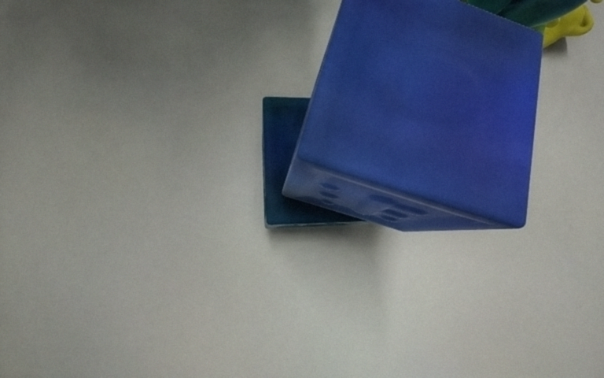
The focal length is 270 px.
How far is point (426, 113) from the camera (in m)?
0.06
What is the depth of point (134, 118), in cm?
15.7
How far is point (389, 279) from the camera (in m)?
0.16
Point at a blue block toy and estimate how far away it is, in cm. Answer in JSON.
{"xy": [404, 112], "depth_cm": 6.0}
